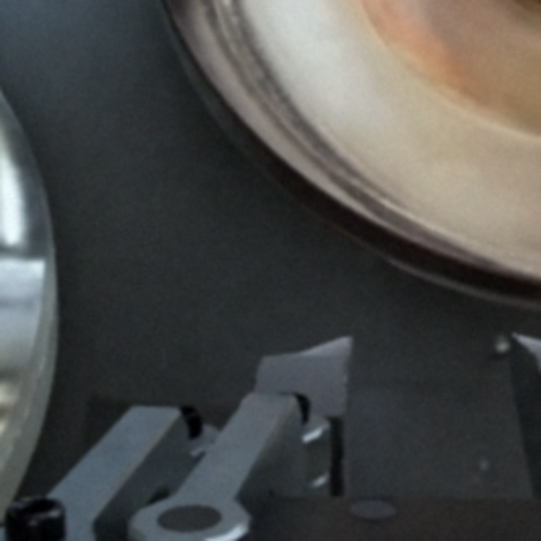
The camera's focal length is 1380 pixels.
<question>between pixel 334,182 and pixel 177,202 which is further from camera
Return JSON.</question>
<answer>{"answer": "pixel 177,202"}</answer>
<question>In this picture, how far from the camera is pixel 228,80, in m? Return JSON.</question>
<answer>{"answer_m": 0.301}</answer>
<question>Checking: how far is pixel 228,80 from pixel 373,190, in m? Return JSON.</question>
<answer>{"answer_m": 0.040}</answer>
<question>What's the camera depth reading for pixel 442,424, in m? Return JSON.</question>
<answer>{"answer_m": 0.320}</answer>
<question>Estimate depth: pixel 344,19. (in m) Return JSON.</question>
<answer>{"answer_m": 0.321}</answer>
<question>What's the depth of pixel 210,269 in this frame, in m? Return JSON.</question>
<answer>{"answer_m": 0.332}</answer>
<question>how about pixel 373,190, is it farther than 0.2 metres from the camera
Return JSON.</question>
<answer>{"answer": true}</answer>
